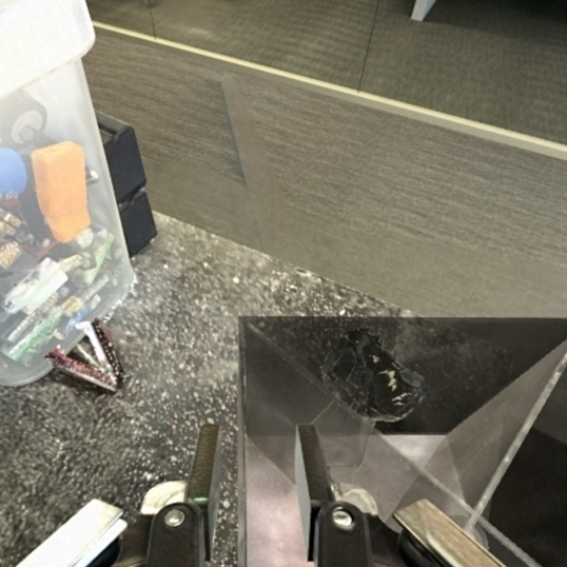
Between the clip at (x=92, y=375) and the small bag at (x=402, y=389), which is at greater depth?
clip
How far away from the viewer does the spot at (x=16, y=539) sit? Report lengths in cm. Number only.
23.2
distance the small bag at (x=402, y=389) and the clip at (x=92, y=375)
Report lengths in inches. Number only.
9.2
